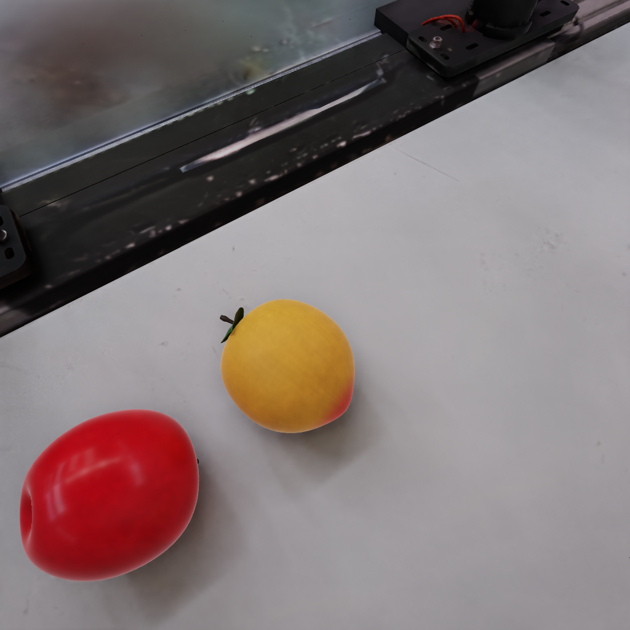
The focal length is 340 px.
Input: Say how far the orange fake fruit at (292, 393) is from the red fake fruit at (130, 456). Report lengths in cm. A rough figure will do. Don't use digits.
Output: Eight centimetres
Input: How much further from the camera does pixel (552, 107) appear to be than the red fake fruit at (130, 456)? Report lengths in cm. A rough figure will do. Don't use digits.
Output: Nineteen centimetres
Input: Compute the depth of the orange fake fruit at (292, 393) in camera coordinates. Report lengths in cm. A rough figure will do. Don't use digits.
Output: Seventeen centimetres
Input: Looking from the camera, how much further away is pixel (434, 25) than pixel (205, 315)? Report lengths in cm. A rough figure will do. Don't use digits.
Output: Eleven centimetres
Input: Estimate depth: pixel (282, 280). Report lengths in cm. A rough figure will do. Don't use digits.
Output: Twenty-seven centimetres
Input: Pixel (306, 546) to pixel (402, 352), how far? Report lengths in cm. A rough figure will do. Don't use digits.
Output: Fourteen centimetres
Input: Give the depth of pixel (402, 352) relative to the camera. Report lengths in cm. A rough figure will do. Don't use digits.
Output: Twenty-five centimetres
